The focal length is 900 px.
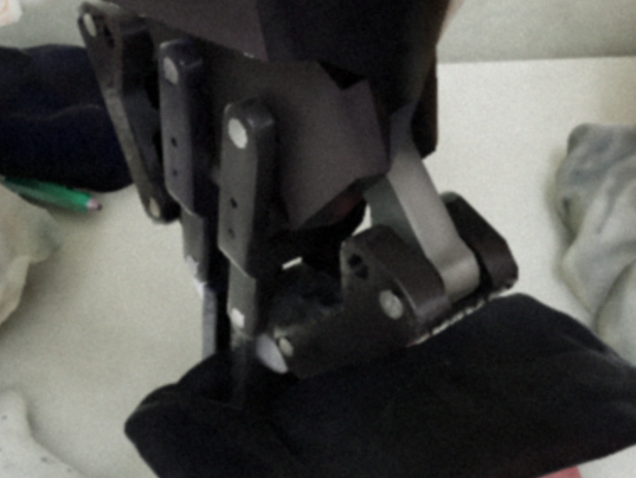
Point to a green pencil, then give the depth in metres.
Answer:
(32,187), 0.355 metres

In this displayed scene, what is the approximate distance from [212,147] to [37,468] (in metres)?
0.117

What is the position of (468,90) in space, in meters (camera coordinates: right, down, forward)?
(0.076, -0.075, 0.451)

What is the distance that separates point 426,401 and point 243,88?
0.108 metres

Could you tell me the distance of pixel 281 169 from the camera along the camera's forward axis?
18.2 cm

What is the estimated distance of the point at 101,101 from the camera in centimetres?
38.1

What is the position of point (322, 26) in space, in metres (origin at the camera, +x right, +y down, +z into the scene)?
(0.001, -0.034, 0.144)

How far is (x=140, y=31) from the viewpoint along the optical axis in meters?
0.215

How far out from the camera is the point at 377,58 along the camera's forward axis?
15.2 centimetres

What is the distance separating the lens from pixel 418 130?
0.549 feet

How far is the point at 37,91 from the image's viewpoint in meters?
0.375

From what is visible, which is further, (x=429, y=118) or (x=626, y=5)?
(x=626, y=5)

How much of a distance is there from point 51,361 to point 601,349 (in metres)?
0.181

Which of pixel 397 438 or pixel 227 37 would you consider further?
pixel 397 438

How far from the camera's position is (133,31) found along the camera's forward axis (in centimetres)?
21.4

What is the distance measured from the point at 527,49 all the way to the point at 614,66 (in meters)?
0.049

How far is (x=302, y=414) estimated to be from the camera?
25.0 centimetres
